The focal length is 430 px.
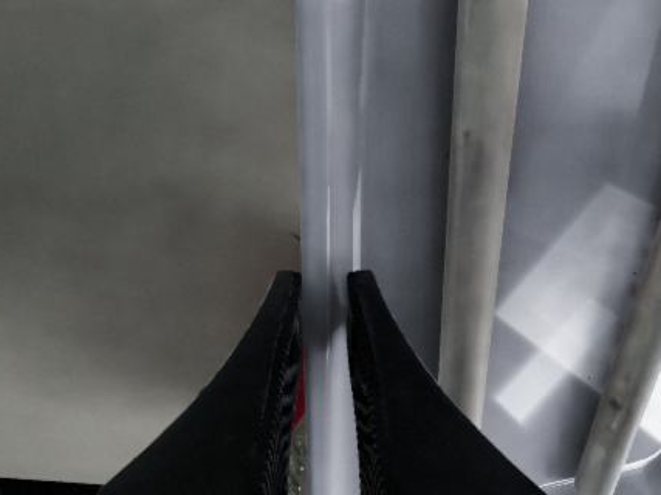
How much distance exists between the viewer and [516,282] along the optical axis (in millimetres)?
142

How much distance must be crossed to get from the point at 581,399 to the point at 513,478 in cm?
14.0

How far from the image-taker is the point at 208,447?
0.218 ft

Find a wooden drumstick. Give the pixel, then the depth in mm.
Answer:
[499,70], 95 mm

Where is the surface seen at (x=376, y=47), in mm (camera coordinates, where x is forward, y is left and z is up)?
(103, -11, 48)

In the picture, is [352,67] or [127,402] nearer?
[352,67]

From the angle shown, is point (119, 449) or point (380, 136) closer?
point (380, 136)

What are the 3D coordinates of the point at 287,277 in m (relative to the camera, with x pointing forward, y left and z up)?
(0.114, 0.012, -0.008)

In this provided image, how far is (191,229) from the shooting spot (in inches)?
9.23

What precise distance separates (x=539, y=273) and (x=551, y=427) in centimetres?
7.6

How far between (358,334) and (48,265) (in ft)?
0.665

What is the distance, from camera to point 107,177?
0.213 metres

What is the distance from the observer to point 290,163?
0.232 metres

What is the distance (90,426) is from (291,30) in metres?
0.266

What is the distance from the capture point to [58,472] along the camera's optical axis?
11.05 inches

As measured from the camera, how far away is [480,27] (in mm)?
92

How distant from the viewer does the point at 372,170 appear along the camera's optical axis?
0.377ft

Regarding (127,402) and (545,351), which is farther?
(127,402)
